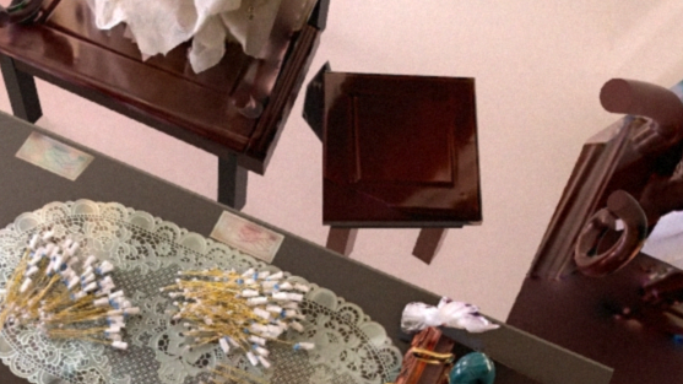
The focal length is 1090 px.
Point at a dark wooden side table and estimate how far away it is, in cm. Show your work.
Position in the image: (415, 160)
Opposite edges: (322, 165), (479, 157)
Size in the image = sqrt((479 - 322)**2 + (165 - 157)**2) = 157 px
Actual size ~ 34.6 cm
Depth = focal length * actual size / size in the image = 1090 * 34.6 / 157 = 240.2 cm
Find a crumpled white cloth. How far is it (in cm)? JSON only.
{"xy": [167, 14], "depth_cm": 241.5}
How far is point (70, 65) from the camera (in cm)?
241.1
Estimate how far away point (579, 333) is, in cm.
219.0
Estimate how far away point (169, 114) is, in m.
2.371
